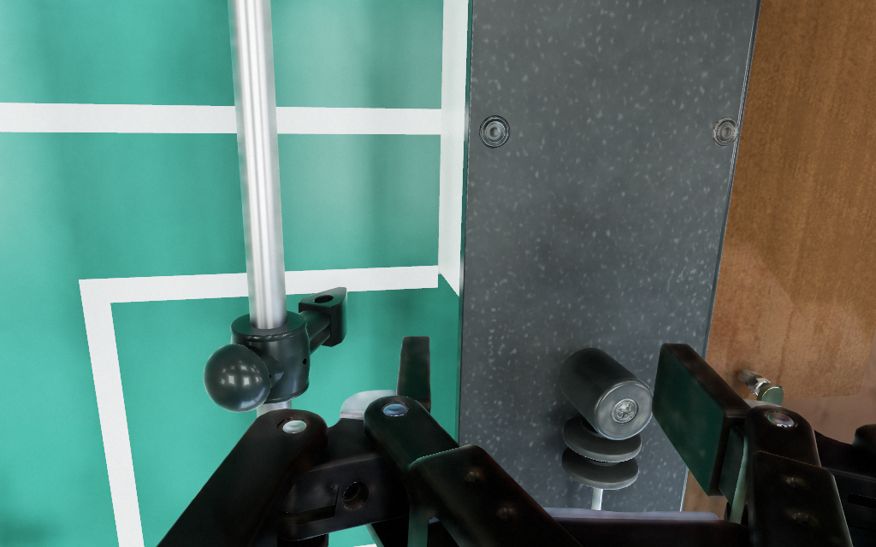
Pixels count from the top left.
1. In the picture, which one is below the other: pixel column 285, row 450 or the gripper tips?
Pixel column 285, row 450.
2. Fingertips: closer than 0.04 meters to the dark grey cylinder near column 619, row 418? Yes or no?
No.
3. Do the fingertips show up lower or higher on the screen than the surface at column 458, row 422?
Higher.
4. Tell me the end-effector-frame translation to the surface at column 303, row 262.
Left 0.100 meters, down 0.022 meters, forward 0.177 meters.
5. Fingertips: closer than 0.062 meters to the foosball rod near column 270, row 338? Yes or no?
No.
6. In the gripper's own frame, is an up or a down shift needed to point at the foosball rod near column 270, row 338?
Down.
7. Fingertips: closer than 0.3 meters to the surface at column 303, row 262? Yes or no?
Yes.
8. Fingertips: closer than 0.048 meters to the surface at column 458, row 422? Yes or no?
No.
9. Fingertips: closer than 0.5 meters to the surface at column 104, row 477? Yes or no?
Yes.
